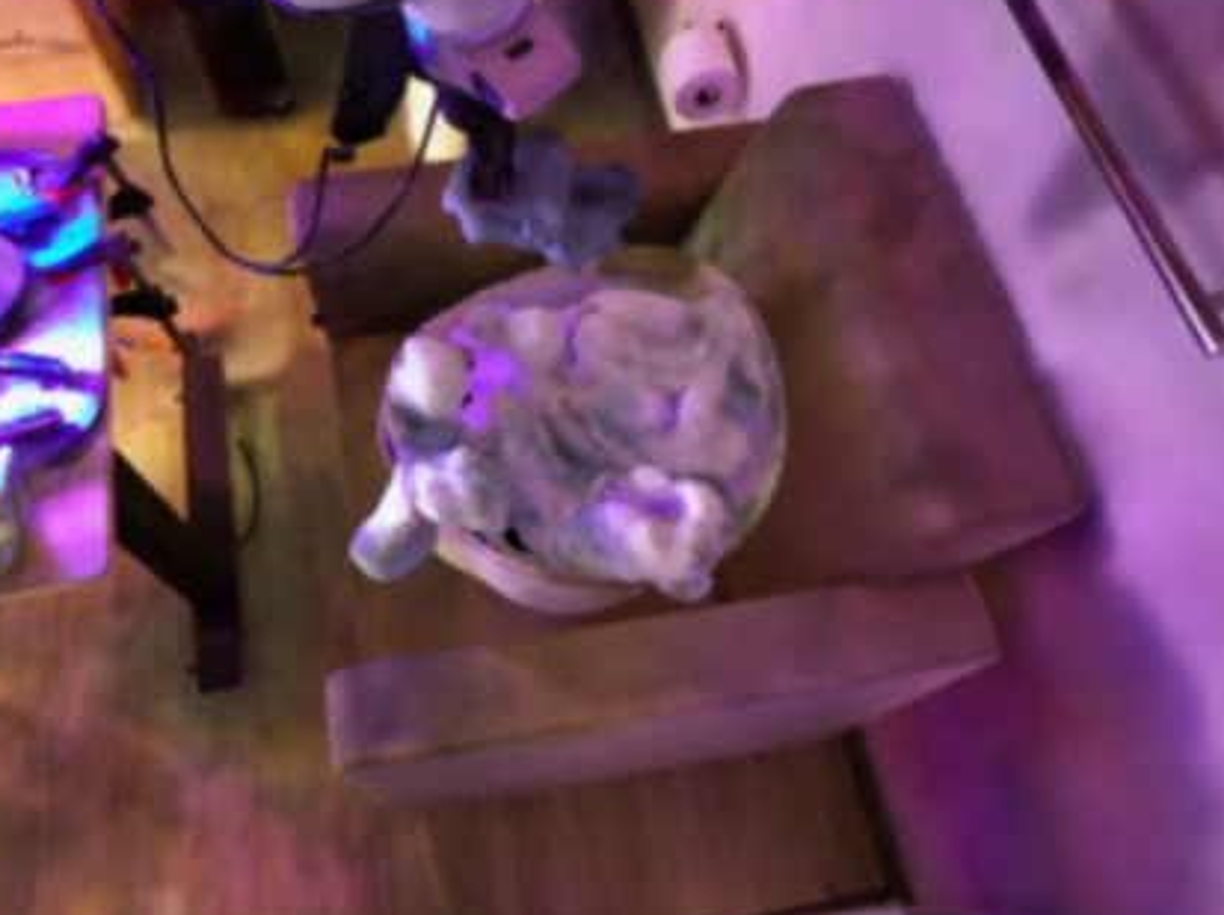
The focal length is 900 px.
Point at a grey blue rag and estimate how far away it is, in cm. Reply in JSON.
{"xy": [597, 196], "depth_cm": 82.4}
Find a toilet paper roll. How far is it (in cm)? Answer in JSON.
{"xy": [680, 63], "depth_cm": 153.0}
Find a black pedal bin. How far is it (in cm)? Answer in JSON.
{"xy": [238, 75], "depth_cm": 204.0}
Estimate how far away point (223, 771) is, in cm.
152.9
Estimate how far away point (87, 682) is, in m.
1.59
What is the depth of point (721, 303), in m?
1.02
